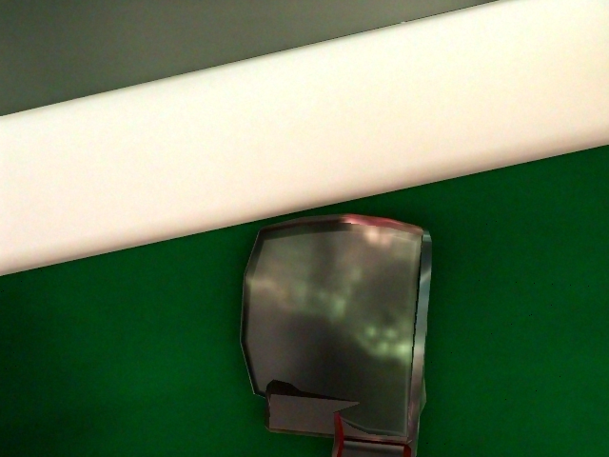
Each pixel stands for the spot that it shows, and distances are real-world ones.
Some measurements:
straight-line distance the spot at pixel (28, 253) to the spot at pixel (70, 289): 0.6 inches.
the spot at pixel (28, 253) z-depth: 6.6 inches.
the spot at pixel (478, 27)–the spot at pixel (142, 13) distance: 3.2 inches.
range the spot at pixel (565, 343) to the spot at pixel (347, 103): 3.5 inches.
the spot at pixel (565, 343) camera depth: 6.9 inches.
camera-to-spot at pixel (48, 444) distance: 7.3 inches.
